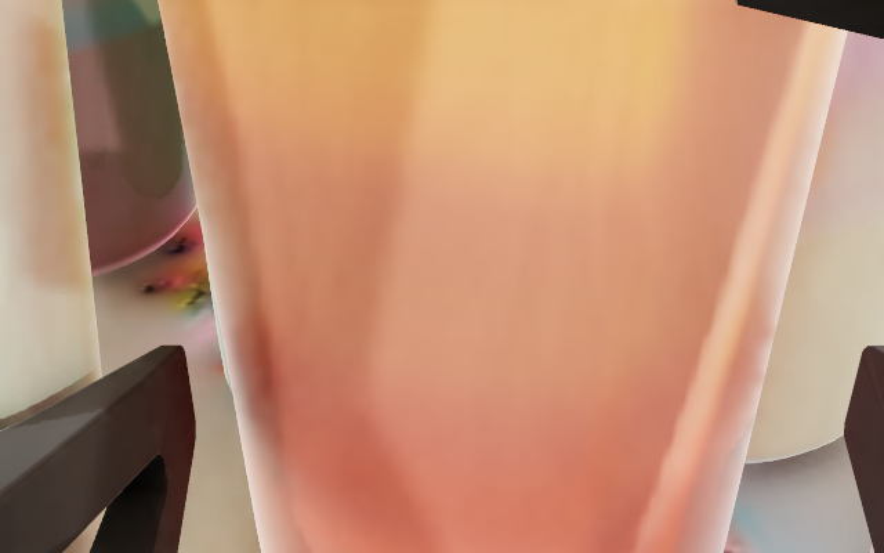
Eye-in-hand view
Q1. Tell me the sideways distance I'd have to cover to line up with the surface at (129, 98).
A1. Left by 0.078m.

Q2. so is the surface at (848, 123) left of the tool tip or what
Yes or no?
A2. No.

Q3. would 0.3m of forward travel leave the gripper short of the surface at (129, 98)
Yes or no?
A3. No.

Q4. Estimate the left/right move needed to align the gripper with the surface at (147, 214).
A4. Left by 0.080m.

